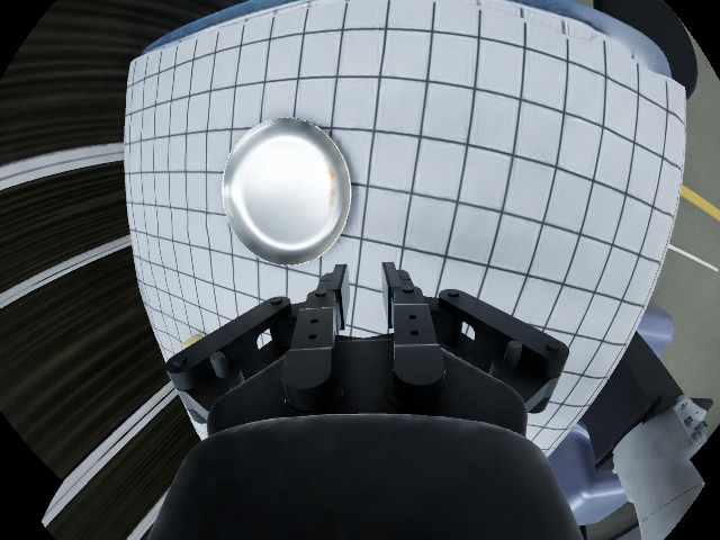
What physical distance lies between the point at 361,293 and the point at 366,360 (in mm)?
193

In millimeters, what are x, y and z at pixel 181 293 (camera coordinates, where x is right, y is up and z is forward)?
(-269, -35, 363)

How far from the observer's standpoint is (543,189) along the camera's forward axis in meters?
0.185

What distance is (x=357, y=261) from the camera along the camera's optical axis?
26.0 cm

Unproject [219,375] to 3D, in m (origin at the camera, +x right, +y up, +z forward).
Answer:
(-0.045, -0.034, 0.078)

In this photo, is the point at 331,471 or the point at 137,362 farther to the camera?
the point at 137,362

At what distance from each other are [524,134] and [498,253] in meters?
0.102

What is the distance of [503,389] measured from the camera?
60 mm

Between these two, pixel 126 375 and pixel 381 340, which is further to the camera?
pixel 126 375

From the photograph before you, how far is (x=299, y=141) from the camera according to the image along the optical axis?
229 millimetres

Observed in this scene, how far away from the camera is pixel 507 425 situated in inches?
1.96

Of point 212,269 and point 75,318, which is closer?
point 212,269

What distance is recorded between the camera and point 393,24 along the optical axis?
6.64 inches

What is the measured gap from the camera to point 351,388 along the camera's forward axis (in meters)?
0.067

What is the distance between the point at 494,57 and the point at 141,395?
42.06 inches

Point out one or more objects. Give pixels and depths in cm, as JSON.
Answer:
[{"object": "silver dish", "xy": [293, 197], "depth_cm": 25.2}]

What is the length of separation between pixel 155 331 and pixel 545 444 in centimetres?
68.0

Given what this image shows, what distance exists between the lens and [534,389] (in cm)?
6.5
